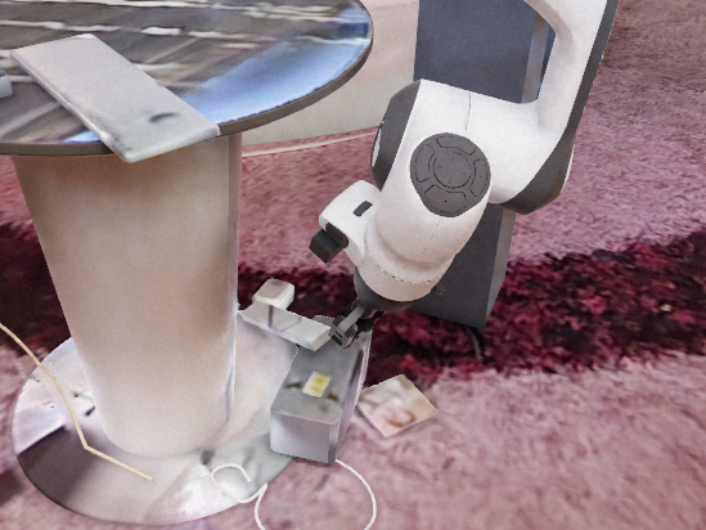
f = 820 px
Using depth, how far is the small square tile at pixel (x=390, y=407) from the white remote control at pixel (x=314, y=335)?
(A) 2 cm
(B) 4 cm
(C) 7 cm
(D) 14 cm
=> D
In the actual world, the small pale-yellow block at pixel (x=314, y=381) is how far from point (x=702, y=191)?
(A) 97 cm
(B) 141 cm
=> A
Point (x=14, y=264) from the white case at pixel (x=99, y=82), distance?
(A) 19 cm
(B) 153 cm
(C) 38 cm
(D) 76 cm
=> D
